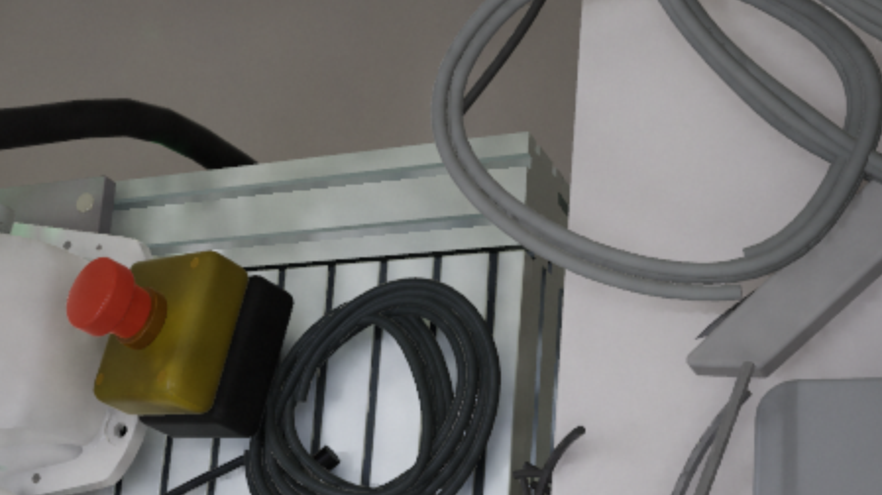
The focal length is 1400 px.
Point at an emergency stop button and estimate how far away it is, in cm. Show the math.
Pixel: (191, 348)
Edges: (67, 309), (276, 367)
Apparent span = √((276 − 67)² + (367 − 309)²) = 217 px
Physical span ≈ 10.8 cm
Depth = focal length × physical span / apparent span = 1400 × 10.8 / 217 = 69.7 cm
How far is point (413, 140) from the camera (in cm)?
160.2
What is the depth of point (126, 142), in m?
1.797
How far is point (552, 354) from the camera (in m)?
0.735
